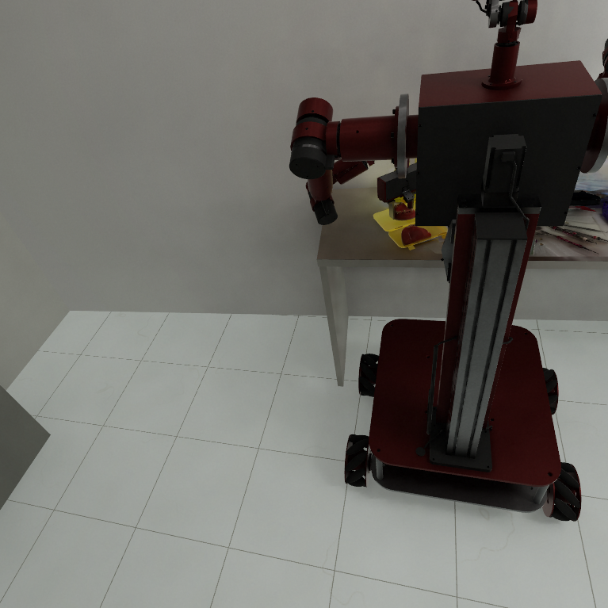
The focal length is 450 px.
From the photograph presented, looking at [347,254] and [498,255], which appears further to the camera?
[347,254]

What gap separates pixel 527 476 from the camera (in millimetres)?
1273

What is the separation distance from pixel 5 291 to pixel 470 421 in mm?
2230

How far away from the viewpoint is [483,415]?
3.796 feet

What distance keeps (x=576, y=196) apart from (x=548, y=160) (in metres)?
0.675

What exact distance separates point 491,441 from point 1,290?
2288 mm

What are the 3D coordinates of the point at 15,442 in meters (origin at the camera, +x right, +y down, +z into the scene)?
(-1.167, 0.561, 1.780)

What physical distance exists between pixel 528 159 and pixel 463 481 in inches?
40.97

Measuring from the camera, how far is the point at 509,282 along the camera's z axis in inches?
33.30

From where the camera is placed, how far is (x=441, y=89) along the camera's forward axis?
2.925 ft

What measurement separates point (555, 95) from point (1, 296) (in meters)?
2.430

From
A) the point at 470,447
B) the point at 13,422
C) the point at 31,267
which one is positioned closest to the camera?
the point at 470,447

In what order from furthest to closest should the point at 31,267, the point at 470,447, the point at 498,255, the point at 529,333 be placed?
the point at 31,267 > the point at 529,333 > the point at 470,447 > the point at 498,255

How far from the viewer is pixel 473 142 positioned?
0.870 meters

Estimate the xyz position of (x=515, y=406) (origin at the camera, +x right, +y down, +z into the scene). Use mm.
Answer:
(666, 321, 1430)

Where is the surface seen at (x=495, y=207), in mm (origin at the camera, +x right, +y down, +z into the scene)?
(353, -179, 832)

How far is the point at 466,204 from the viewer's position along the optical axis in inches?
33.57

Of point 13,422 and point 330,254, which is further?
point 13,422

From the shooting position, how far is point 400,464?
1346 millimetres

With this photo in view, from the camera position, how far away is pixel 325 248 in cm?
150.8

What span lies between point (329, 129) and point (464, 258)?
404 mm

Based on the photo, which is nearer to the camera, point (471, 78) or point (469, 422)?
point (471, 78)

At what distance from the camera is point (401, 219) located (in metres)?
1.528
